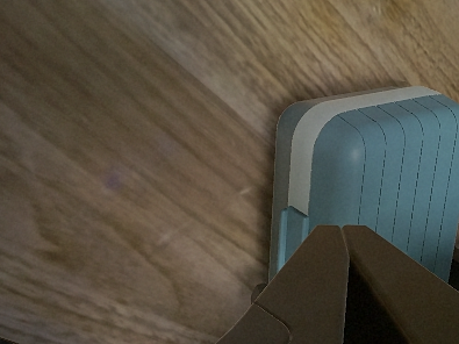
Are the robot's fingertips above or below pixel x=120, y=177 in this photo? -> The robot's fingertips appear below pixel x=120, y=177 in the photo.
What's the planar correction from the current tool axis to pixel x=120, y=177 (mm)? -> Go 65 millimeters to the left and 32 millimeters down.
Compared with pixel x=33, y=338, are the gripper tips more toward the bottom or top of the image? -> The gripper tips are closer to the top edge than pixel x=33, y=338.
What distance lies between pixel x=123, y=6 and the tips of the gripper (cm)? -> That's about 13 centimeters.
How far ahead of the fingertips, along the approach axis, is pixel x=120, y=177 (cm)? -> Roughly 11 centimeters ahead of the tips.
